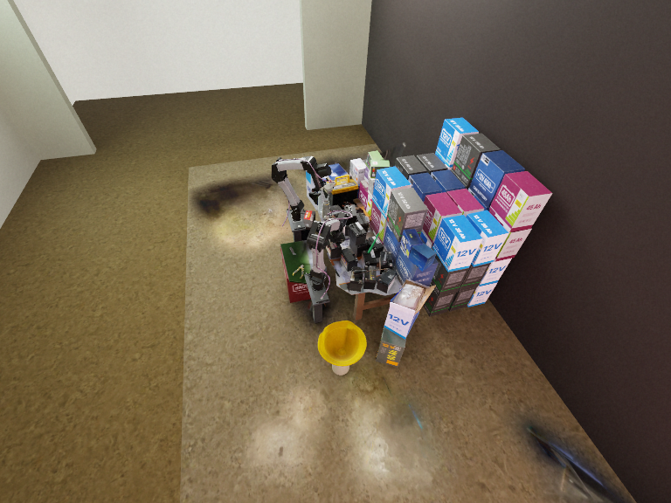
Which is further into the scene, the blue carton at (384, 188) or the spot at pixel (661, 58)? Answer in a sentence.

Comparing how far the blue carton at (384, 188) and the spot at pixel (661, 58) are from the camera, the farther is the blue carton at (384, 188).

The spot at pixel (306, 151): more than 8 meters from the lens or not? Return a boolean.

false

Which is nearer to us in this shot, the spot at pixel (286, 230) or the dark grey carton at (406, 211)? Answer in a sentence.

Of the dark grey carton at (406, 211) and the spot at pixel (286, 230), the one nearer the lens is the dark grey carton at (406, 211).

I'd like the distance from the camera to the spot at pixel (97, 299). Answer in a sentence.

Seen from the camera, the spot at pixel (97, 299) lies at a depth of 2.26 meters.

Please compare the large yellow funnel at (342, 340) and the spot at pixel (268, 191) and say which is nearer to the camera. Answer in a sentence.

Between the large yellow funnel at (342, 340) and the spot at pixel (268, 191), the one that comes first in depth is the large yellow funnel at (342, 340).

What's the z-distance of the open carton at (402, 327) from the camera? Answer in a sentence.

The camera sees the open carton at (402, 327) at a depth of 1.76 meters.

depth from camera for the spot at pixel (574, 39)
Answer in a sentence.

From the viewpoint of this photo, the spot at pixel (574, 39) is 1.42 meters away.

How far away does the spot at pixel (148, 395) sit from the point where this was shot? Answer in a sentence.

The distance between the camera and the spot at pixel (148, 395) comes out to 1.83 meters.

